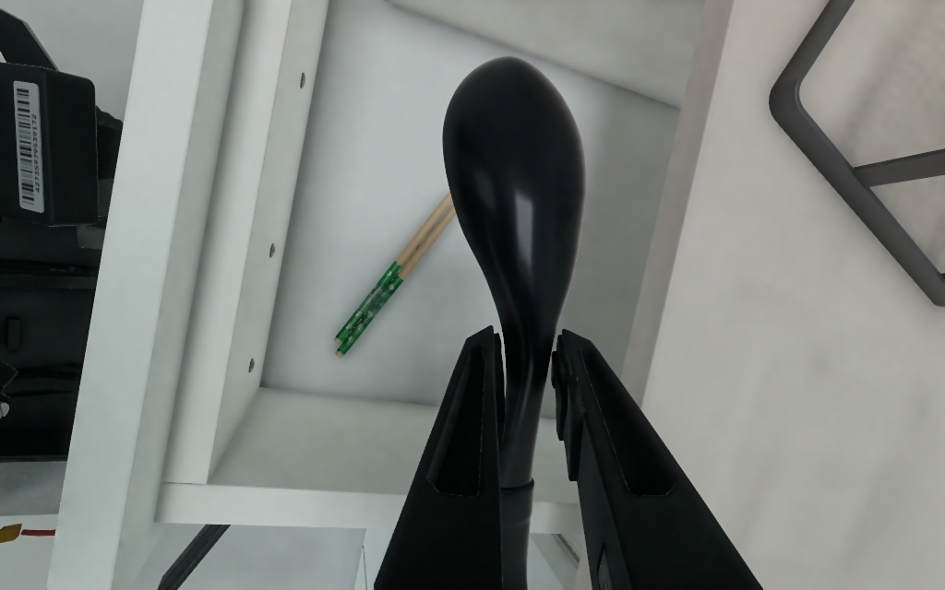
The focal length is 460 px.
<question>Give the depth of the wooden chopstick at pixel (374, 298) relative to the camera. Reply in plain English.</question>
<answer>Roughly 34.1 cm from the viewpoint.</answer>
<question>Where does the dark gray rack at pixel (800, 123) sit, left or right, with respect to the gripper? Reply in plain English.</question>
<answer>Right, no doubt.</answer>
<question>left or right for the wooden chopstick at pixel (374, 298)
Reply in plain English.</question>
<answer>I'd say left.</answer>
<question>In gripper-forward terms, how far away is the dark gray rack at pixel (800, 123) from the tips? Reply in plain English.</question>
<answer>Close to 9.4 cm.</answer>
